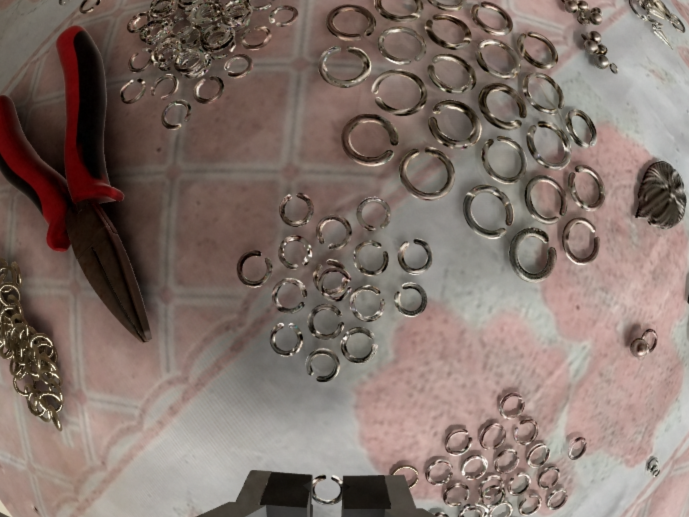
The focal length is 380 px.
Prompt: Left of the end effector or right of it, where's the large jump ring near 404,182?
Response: right

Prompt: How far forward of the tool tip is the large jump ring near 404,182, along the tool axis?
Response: 0.7 inches

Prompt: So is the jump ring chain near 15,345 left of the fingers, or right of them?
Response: left

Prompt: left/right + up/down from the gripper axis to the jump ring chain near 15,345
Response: left: 4.3 inches; up: 1.3 inches

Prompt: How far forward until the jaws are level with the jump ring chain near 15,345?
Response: 0.5 inches

